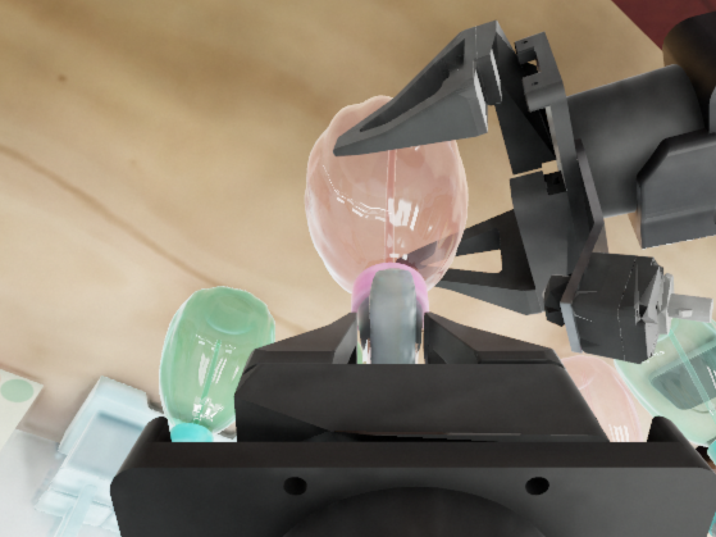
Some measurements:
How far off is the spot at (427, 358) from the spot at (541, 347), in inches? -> Approximately 2.6 inches.
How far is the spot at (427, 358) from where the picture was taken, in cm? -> That's 17.5 centimeters.
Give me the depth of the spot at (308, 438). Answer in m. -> The spot at (308, 438) sits about 0.098 meters away.
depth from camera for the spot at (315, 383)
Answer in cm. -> Close to 10.3 centimeters.
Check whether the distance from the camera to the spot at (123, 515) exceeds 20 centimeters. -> No
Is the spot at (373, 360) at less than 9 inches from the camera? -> Yes
